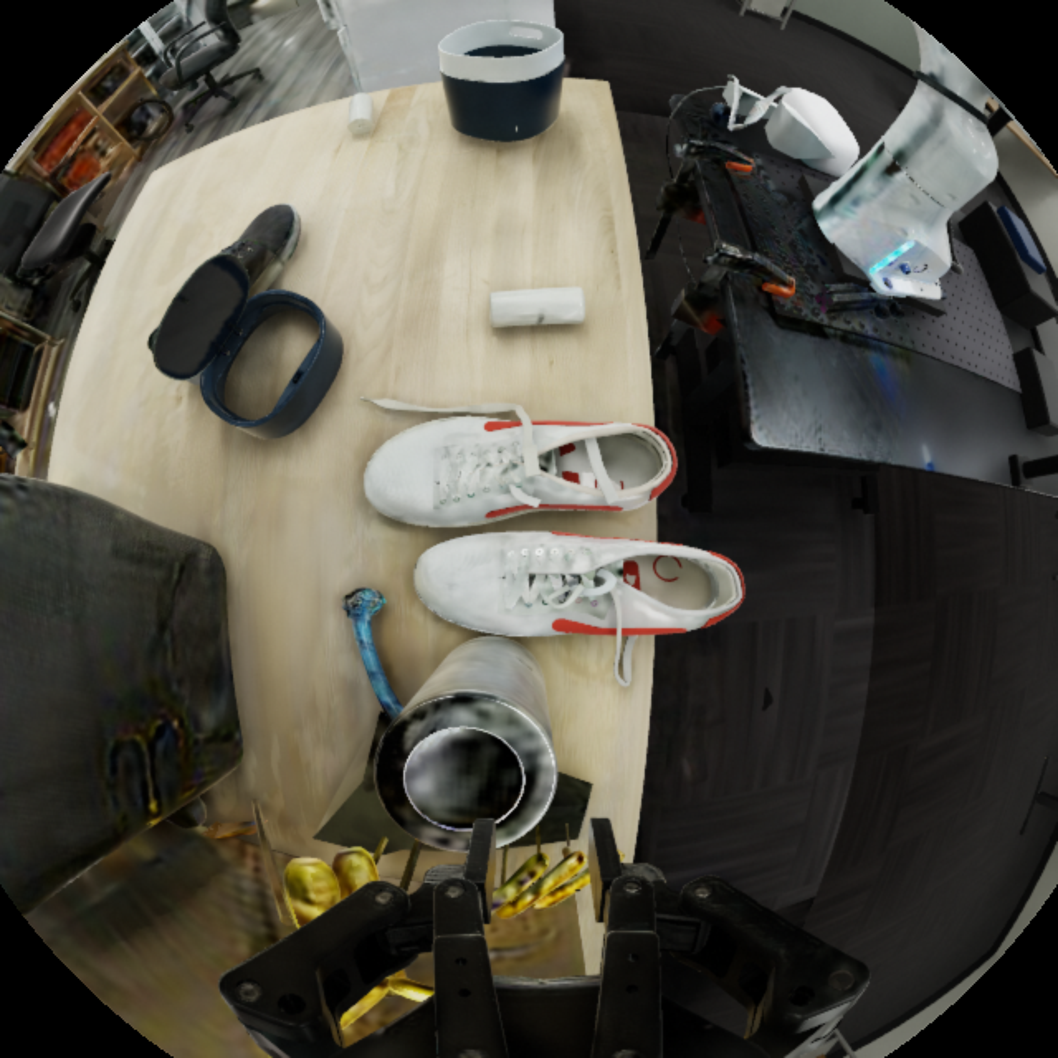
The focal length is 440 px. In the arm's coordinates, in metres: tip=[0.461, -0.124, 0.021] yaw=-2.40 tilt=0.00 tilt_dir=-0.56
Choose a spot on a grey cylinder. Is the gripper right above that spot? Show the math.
Grey cylinder: pixel (486, 668)
Spot straight below the gripper: (537, 767)
Error right in the image ≈ -0.028 m
Error up in the image ≈ 0.039 m
Image right, in the arm's axes = (cos(yaw), sin(yaw)) = (cos(-2.40), sin(-2.40)) = (-0.737, -0.675)
Image up, in the arm's axes = (-sin(yaw), cos(yaw)) = (0.675, -0.737)
Move = error right × image right + error up × image up = -0.028 × (-0.737, -0.675) + 0.039 × (0.675, -0.737) = (0.047, -0.010) m
New position = tip + move = (0.461, -0.124) + (0.047, -0.010) = (0.508, -0.134) m
Distance to move = √(0.047² + (-0.010)²) = 0.048 m
Lined up (within 0.02 m)? 0.048 ≥ 0.02, so no
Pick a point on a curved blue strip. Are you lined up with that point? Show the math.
Curved blue strip: pixel (357, 610)
Spot straight below the gripper: (537, 767)
Error right in the image ≈ -0.141 m
Error up in the image ≈ 0.058 m
Image right, in the arm's axes = (cos(yaw), sin(yaw)) = (cos(-2.40), sin(-2.40)) = (-0.737, -0.675)
Image up, in the arm's axes = (-sin(yaw), cos(yaw)) = (0.675, -0.737)
Move = error right × image right + error up × image up = -0.141 × (-0.737, -0.675) + 0.058 × (0.675, -0.737) = (0.143, 0.052) m
New position = tip + move = (0.461, -0.124) + (0.143, 0.052) = (0.604, -0.072) m
Distance to move = √(0.143² + 0.052²) = 0.152 m
Lined up (within 0.02 m)? 0.152 ≥ 0.02, so no
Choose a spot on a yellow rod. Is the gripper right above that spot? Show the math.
Yellow rod: pixel (576, 865)
Spot straight below the gripper: (537, 767)
Error right in the image ≈ 0.026 m
Error up in the image ≈ -0.099 m
Image right, in the arm's axes = (cos(yaw), sin(yaw)) = (cos(-2.40), sin(-2.40)) = (-0.737, -0.675)
Image up, in the arm's axes = (-sin(yaw), cos(yaw)) = (0.675, -0.737)
Move = error right × image right + error up × image up = 0.026 × (-0.737, -0.675) + (-0.099) × (0.675, -0.737) = (-0.086, 0.055) m
New position = tip + move = (0.461, -0.124) + (-0.086, 0.055) = (0.375, -0.069) m
Distance to move = √((-0.086)² + 0.055²) = 0.102 m
Lined up (within 0.02 m)? 0.102 ≥ 0.02, so no
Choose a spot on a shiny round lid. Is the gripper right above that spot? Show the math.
Shiny round lid: pixel (450, 779)
Spot straight below the gripper: (537, 767)
Error right in the image ≈ -0.043 m
Error up in the image ≈ -0.008 m
Image right, in the arm's axes = (cos(yaw), sin(yaw)) = (cos(-2.40), sin(-2.40)) = (-0.737, -0.675)
Image up, in the arm's axes = (-sin(yaw), cos(yaw)) = (0.675, -0.737)
Move = error right × image right + error up × image up = -0.043 × (-0.737, -0.675) + (-0.008) × (0.675, -0.737) = (0.026, 0.035) m
New position = tip + move = (0.461, -0.124) + (0.026, 0.035) = (0.487, -0.089) m
Distance to move = √(0.026² + 0.035²) = 0.044 m
Lined up (within 0.02 m)? 0.044 ≥ 0.02, so no
